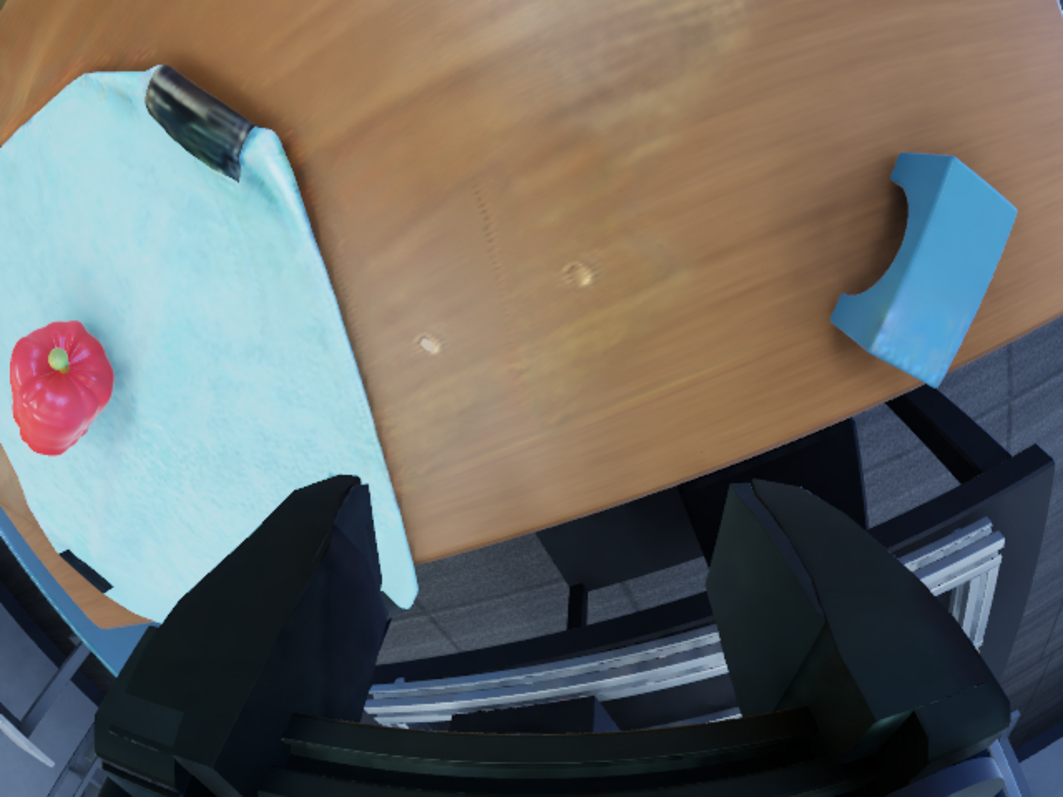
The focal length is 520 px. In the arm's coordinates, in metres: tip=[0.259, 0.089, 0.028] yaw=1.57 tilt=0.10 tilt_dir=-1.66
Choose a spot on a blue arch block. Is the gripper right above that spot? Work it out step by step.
Blue arch block: at (929, 293)
Spot straight below the gripper: (570, 336)
Error right in the picture ≈ 0.097 m
Error up in the picture ≈ 0.029 m
Picture right, in the arm's axes = (cos(yaw), sin(yaw)) = (cos(1.57), sin(1.57)) = (0.001, 1.000)
Picture up, in the arm's axes = (-sin(yaw), cos(yaw)) = (-1.000, 0.001)
Move = error right * picture right + error up * picture up = 0.097 * (0.001, 1.000) + 0.029 * (-1.000, 0.001) = (-0.029, 0.097) m
Target = tip + move = (0.259, 0.089) + (-0.029, 0.097) = (0.230, 0.186) m
Distance to move = sqrt((-0.029)^2 + 0.097^2) = 0.101 m
Lined up (within 0.02 m)? 0.101 >= 0.02, so no
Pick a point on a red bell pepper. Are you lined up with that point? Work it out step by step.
Red bell pepper: at (72, 394)
Spot straight below the gripper: (570, 336)
Error right in the picture ≈ -0.189 m
Error up in the picture ≈ -0.011 m
Picture right, in the arm's axes = (cos(yaw), sin(yaw)) = (cos(1.57), sin(1.57)) = (0.001, 1.000)
Picture up, in the arm's axes = (-sin(yaw), cos(yaw)) = (-1.000, 0.001)
Move = error right * picture right + error up * picture up = -0.189 * (0.001, 1.000) + (-0.011) * (-1.000, 0.001) = (0.011, -0.189) m
Target = tip + move = (0.259, 0.089) + (0.011, -0.189) = (0.270, -0.100) m
Distance to move = sqrt(0.011^2 + (-0.189)^2) = 0.189 m
Lined up (within 0.02 m)? 0.189 >= 0.02, so no
